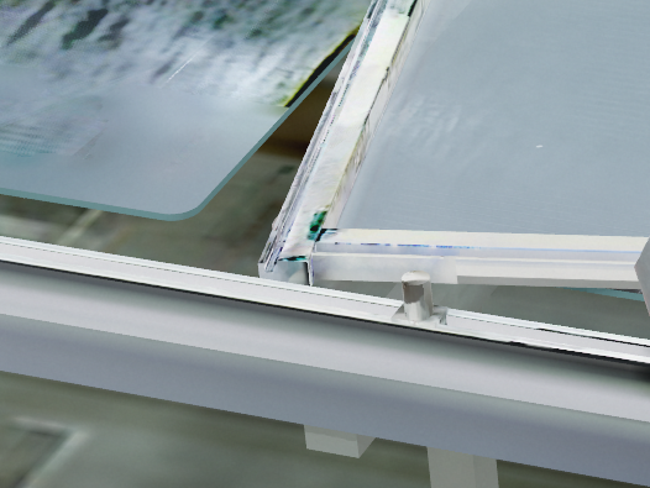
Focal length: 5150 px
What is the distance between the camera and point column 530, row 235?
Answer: 3.85 metres
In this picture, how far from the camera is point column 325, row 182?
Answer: 3.94 metres
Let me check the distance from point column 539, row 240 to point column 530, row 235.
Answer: 0.01 metres
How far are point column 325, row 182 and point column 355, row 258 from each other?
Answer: 0.11 metres
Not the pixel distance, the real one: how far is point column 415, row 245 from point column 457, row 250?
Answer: 0.03 metres
